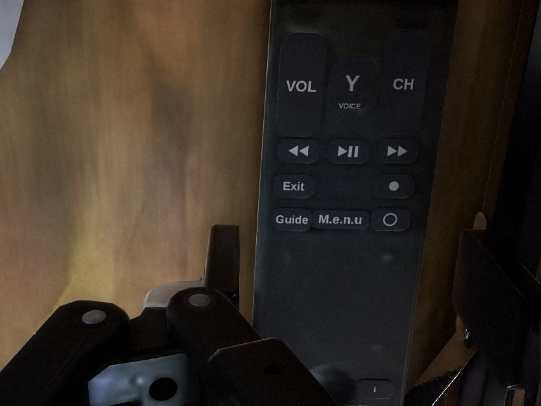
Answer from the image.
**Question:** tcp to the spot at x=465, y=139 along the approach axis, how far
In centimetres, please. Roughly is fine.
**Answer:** 3 cm

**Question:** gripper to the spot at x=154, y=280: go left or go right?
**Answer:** left

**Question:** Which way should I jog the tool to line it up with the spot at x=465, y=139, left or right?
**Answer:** right

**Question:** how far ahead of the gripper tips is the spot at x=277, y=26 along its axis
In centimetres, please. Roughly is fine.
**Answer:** 1 cm

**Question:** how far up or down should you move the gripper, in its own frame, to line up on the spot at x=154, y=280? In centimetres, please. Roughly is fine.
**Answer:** 2 cm down

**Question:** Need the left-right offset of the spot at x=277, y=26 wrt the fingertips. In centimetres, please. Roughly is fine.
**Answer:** 2 cm to the left

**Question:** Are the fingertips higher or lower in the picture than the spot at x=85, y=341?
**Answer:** higher

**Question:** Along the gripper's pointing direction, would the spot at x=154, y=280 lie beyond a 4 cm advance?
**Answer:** no

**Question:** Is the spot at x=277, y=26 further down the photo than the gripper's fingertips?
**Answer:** no

